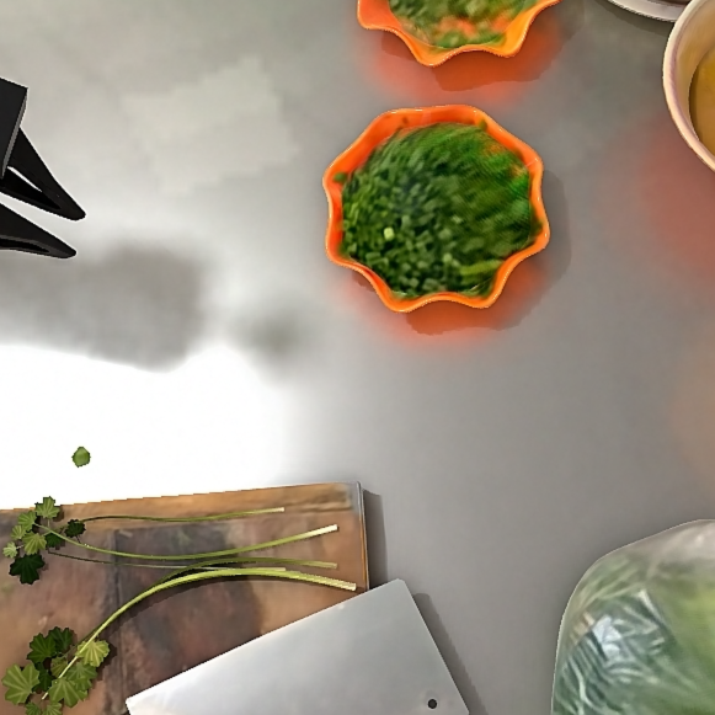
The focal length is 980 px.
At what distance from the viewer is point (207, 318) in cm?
71.8

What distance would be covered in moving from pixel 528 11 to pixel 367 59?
0.127 meters

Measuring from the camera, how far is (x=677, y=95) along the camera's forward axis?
0.664 metres

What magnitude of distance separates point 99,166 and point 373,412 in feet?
0.957

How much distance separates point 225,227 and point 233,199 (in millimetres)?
23

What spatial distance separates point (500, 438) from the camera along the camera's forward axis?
0.674m

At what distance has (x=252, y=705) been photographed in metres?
0.601

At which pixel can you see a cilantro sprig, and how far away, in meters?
(43, 645), 0.620 meters

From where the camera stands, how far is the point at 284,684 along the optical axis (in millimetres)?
604

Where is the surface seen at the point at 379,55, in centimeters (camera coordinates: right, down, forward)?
(1.7, -23.5, 77.6)

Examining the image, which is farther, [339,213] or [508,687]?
[339,213]

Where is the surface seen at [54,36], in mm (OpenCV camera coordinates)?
(-245, -259, 803)

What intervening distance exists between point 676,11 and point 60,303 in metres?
0.507

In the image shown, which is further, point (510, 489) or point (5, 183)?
point (510, 489)

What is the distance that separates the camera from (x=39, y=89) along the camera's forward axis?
31.06 inches

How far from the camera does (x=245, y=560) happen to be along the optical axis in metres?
0.629

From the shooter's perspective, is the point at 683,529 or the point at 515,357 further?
the point at 515,357

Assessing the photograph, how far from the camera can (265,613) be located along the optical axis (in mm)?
622
